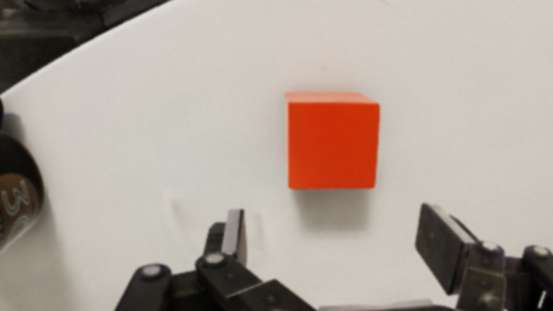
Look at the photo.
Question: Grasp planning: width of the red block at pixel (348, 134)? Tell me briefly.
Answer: Roughly 5.1 cm.

